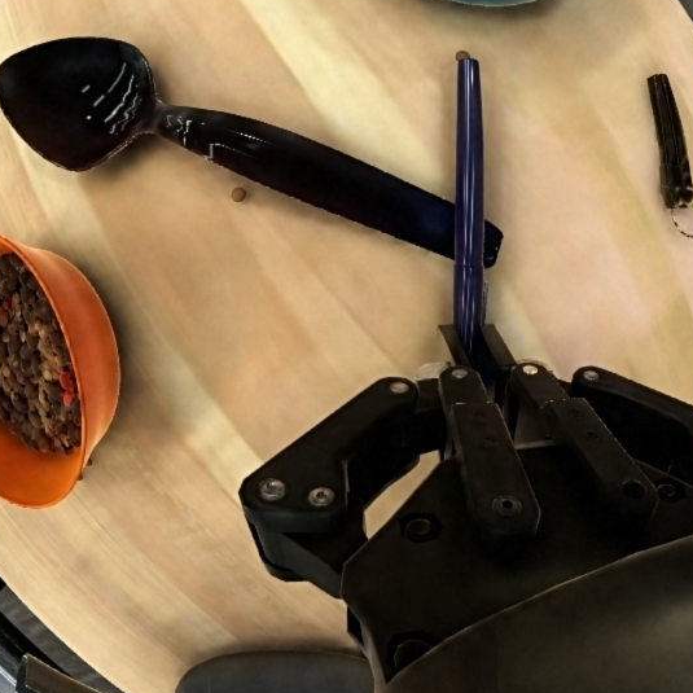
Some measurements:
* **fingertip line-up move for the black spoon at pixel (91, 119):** left: 160 millimeters / up: 103 millimeters
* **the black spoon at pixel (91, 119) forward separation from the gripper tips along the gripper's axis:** 21 millimeters
